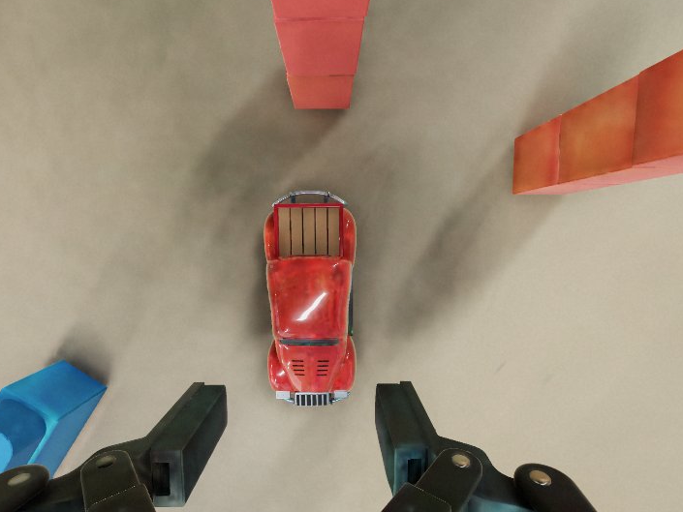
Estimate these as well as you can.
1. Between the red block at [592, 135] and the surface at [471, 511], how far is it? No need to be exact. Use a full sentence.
From the surface at [471, 511] to the red block at [592, 135] it is 14 centimeters.
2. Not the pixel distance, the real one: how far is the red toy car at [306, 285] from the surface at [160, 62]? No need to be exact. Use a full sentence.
The estimated distance from the surface at [160, 62] to the red toy car at [306, 285] is 15 centimeters.
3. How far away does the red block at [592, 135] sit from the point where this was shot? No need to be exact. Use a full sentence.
Seen from the camera, the red block at [592, 135] lies at a depth of 14 centimeters.
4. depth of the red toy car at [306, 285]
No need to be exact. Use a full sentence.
In this image, the depth of the red toy car at [306, 285] is roughly 16 centimeters.
